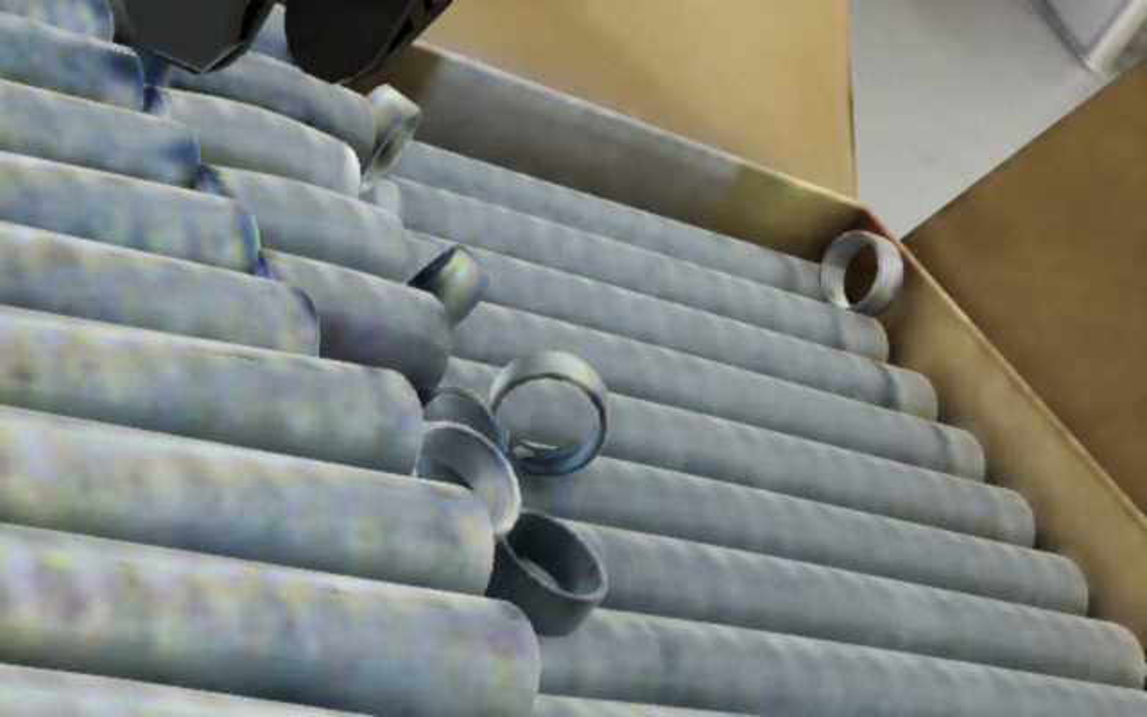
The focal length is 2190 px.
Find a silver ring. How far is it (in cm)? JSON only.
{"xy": [588, 449], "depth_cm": 32.4}
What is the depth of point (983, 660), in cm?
37.0
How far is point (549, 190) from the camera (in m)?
0.42
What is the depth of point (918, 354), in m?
0.46
